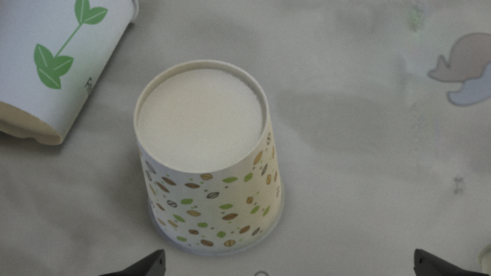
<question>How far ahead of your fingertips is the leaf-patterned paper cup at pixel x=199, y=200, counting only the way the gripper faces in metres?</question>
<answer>About 0.054 metres</answer>
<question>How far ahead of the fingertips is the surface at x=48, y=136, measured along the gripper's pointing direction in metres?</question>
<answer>About 0.131 metres</answer>
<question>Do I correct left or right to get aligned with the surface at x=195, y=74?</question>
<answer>Left</answer>
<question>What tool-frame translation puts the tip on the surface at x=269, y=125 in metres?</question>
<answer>Left by 0.007 metres, up by 0.029 metres, forward by 0.058 metres</answer>
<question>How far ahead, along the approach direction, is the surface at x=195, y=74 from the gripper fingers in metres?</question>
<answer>About 0.078 metres</answer>
